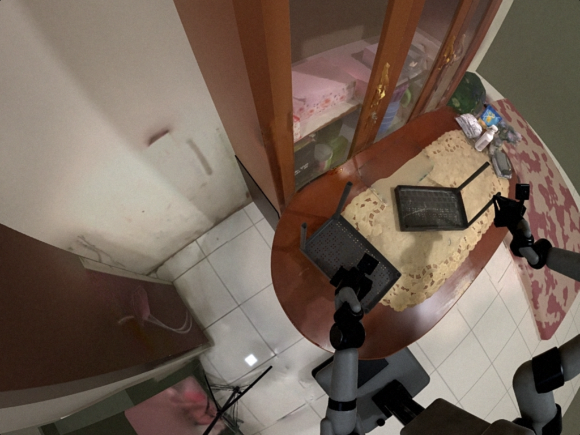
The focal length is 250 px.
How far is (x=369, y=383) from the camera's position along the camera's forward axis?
1.003m

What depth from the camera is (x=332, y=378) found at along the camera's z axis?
45.6cm

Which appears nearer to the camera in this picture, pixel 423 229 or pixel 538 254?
pixel 538 254

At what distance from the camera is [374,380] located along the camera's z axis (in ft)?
3.301

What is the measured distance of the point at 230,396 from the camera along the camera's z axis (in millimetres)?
1017

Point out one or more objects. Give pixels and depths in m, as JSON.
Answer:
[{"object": "flower vase", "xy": [499, 139], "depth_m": 0.852}, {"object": "black tripod stand", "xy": [235, 391], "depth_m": 1.106}, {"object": "dark grey tray", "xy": [437, 204], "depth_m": 0.824}]

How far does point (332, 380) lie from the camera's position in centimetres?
45.2

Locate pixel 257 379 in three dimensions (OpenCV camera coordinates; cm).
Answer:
(-16.3, 82.8, 108.2)

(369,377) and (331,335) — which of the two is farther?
(369,377)

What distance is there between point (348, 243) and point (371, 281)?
16.2 cm

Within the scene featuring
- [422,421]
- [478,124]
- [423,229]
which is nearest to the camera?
[422,421]

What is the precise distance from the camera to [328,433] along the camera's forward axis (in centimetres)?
38.4

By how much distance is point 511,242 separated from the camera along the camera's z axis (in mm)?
449

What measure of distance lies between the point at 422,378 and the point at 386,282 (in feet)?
2.631

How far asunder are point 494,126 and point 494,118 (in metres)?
0.202

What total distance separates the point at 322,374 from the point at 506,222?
1019mm

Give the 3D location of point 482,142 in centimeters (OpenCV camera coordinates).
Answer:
(87.1, -33.9, 85.7)

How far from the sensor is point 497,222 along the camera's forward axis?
1.701 feet
